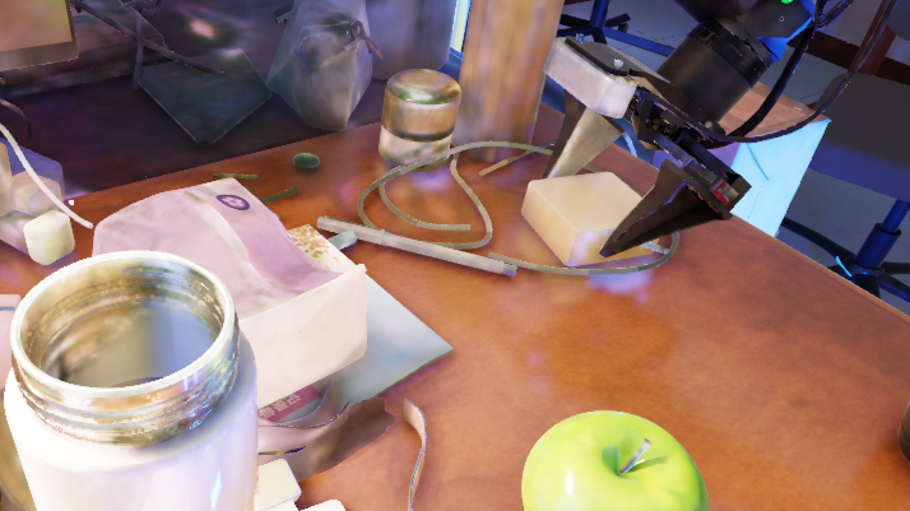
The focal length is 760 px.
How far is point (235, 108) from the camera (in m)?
0.691
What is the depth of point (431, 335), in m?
0.477
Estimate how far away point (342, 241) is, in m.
0.543
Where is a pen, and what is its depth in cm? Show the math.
Pixel: (427, 249)
Endpoints: (317, 219), (515, 272)
Size in the image = sqrt((515 - 317)**2 + (272 - 219)**2) = 205 px
Physical size ~ 14.8 cm
Distance = focal length * physical size / size in the image = 760 * 14.8 / 205 = 54.9 cm
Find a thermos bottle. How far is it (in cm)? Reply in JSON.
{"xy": [139, 459], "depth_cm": 18.2}
